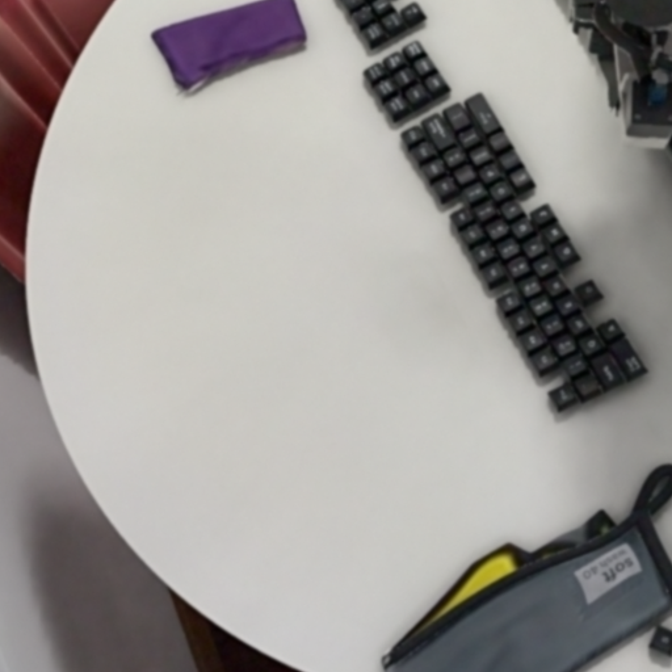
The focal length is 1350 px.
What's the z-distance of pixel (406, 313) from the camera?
1.049 m
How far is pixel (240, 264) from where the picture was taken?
1.093 m
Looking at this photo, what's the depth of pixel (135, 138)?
1.152 m
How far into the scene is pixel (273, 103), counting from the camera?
1.137 m
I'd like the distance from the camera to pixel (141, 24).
1.190 m
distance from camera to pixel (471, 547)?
0.977 m
